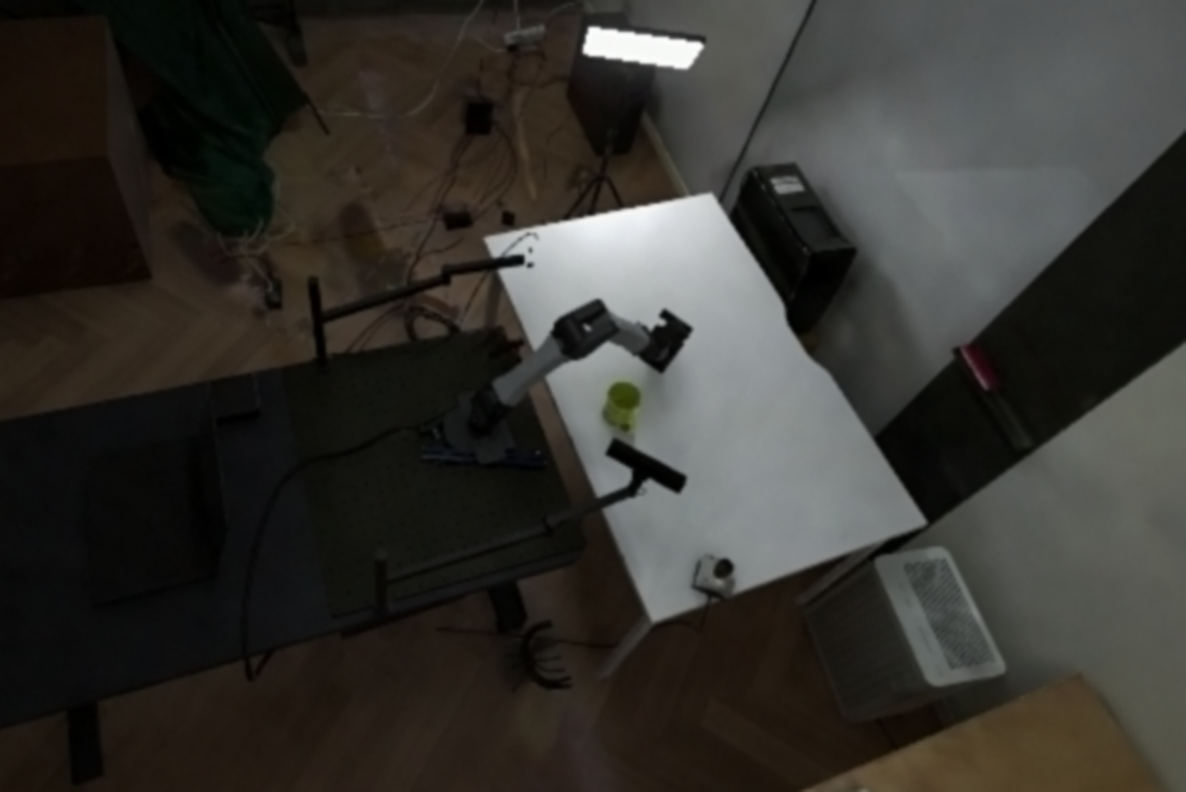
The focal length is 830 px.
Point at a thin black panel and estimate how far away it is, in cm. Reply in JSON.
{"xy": [162, 533], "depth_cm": 183.4}
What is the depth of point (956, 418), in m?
2.34
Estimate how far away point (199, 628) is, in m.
1.75
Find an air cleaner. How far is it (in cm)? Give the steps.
Location: (876, 628)
Edges: (872, 559), (928, 703)
Apparent span = √((928 − 872)² + (703 − 559)²) = 155 px
True span ≈ 45.8 cm
Depth = focal length × true span ÷ apparent span = 830 × 45.8 ÷ 155 = 245.3 cm
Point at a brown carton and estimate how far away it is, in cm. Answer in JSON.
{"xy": [57, 170], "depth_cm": 263.4}
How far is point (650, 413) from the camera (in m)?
2.23
